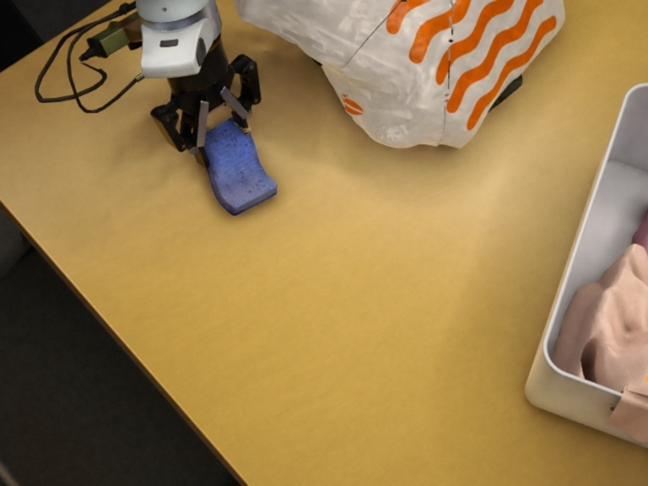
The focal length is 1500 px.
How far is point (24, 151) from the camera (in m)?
1.830
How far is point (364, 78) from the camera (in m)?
1.791
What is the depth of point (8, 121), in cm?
184.5
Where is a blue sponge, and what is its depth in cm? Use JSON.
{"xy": [240, 184], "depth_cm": 181.3}
